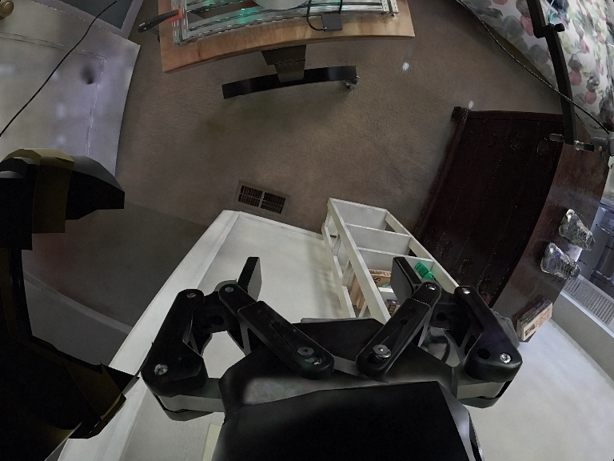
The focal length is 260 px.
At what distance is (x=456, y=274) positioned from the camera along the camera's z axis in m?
1.007

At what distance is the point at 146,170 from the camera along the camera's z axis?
1.256m

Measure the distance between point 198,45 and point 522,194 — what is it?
111.2 centimetres

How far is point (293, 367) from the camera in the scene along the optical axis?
3.00 inches

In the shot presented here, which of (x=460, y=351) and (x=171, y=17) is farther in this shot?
(x=171, y=17)

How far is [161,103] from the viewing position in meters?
1.137

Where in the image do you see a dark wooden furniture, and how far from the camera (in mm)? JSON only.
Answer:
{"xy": [493, 273], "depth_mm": 800}

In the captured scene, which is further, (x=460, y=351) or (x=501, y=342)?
(x=460, y=351)

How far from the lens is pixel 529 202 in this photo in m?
0.695

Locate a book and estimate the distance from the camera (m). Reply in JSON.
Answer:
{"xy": [540, 306], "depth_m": 0.762}

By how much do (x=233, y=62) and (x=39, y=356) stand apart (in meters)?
1.425

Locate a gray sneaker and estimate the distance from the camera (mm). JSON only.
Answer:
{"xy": [572, 231], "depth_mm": 606}

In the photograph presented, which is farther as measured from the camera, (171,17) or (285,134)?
(285,134)

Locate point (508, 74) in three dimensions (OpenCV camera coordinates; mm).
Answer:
(1306, -1015, 1145)

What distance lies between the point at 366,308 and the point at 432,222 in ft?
2.852

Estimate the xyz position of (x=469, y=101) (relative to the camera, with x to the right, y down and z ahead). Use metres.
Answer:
(0.958, -0.760, 1.219)

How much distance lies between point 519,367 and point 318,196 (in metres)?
1.334

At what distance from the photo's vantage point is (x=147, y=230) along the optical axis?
4.527 ft

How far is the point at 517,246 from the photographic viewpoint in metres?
0.717

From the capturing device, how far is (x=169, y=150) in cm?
123.3
